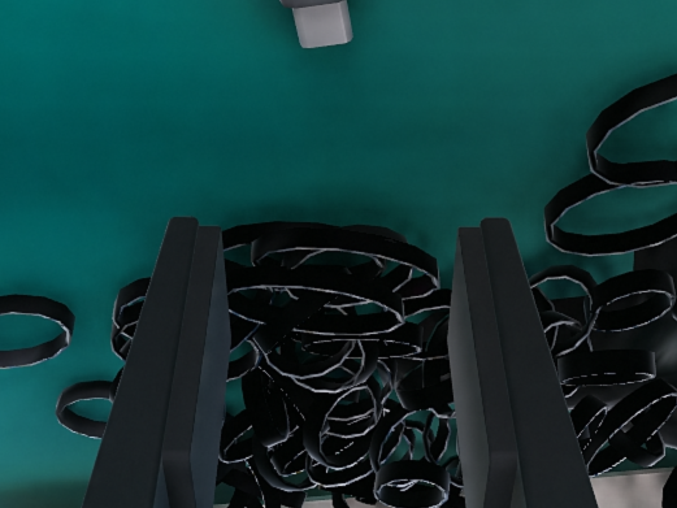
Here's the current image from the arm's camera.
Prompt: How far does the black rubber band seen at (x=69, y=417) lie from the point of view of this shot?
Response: I'd estimate 25.1 cm.

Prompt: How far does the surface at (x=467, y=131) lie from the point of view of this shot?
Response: I'd estimate 17.4 cm.

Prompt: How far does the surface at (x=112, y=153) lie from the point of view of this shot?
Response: I'd estimate 17.8 cm.

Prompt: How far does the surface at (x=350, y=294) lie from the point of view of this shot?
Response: I'd estimate 18.7 cm.

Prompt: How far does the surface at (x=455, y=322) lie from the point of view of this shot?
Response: I'd estimate 14.8 cm.

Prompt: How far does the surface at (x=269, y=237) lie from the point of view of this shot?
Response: I'd estimate 18.4 cm.

